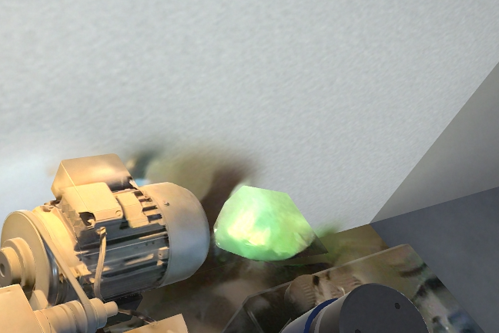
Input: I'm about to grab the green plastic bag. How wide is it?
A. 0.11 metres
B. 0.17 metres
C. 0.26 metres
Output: C
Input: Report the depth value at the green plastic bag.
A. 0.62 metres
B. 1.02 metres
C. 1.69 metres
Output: C
